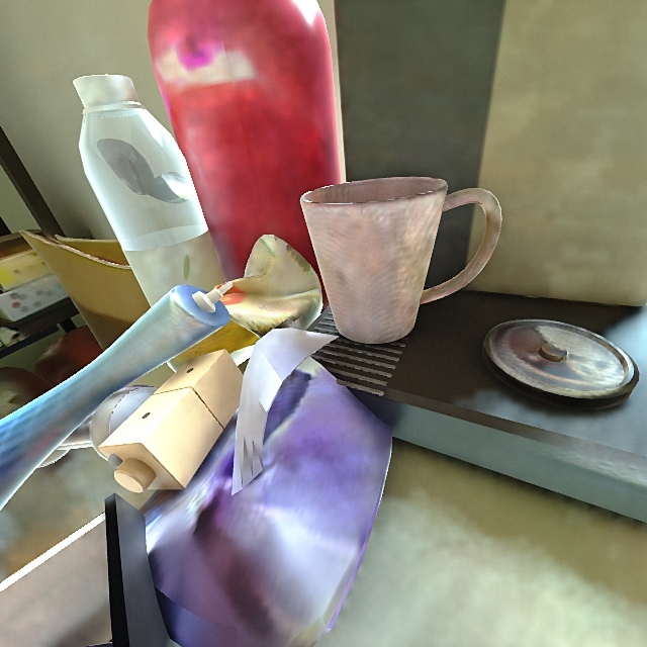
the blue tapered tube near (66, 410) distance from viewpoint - 17.1cm
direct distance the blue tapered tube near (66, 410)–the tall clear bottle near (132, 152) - 20.3cm
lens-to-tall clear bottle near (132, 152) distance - 23.8cm
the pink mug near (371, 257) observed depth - 18.5cm
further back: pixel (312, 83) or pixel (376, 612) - pixel (312, 83)
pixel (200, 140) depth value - 28.0cm
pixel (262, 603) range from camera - 9.8cm
